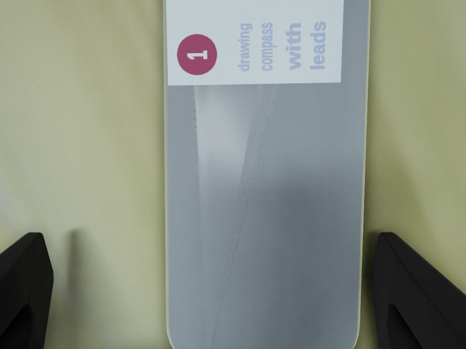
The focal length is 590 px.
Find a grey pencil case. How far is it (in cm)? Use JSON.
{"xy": [285, 199], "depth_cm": 12.6}
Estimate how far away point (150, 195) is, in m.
0.144
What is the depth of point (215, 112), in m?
0.124
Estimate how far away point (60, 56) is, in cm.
14.0
